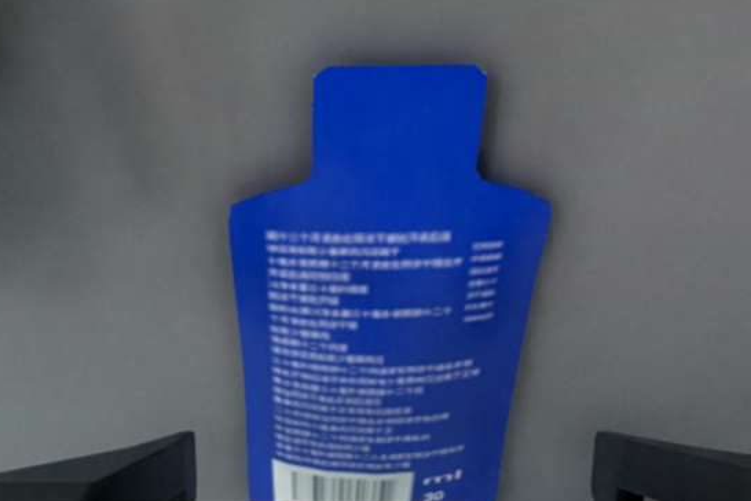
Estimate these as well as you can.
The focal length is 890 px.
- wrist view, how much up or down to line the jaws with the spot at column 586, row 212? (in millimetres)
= up 52
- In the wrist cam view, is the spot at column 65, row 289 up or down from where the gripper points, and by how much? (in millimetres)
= up 33
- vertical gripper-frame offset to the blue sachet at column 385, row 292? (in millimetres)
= up 35
